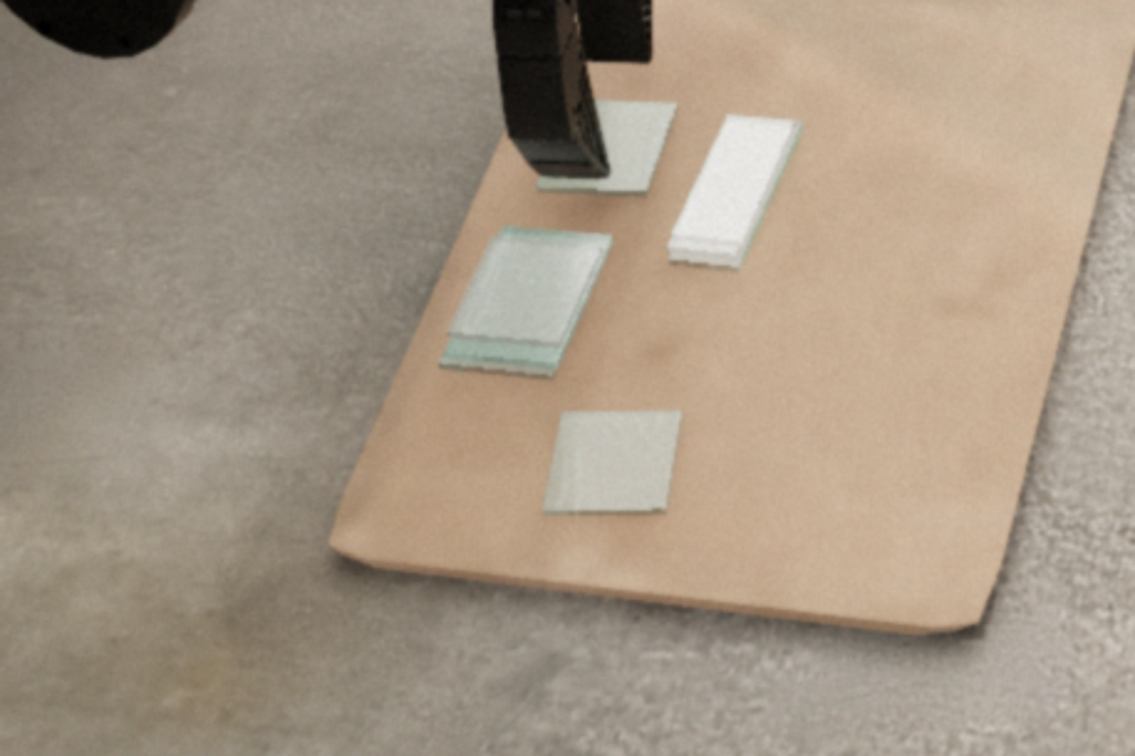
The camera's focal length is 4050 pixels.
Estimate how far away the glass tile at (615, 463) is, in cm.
148.5
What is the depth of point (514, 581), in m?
1.412
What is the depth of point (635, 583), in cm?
139.7
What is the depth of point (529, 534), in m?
1.423
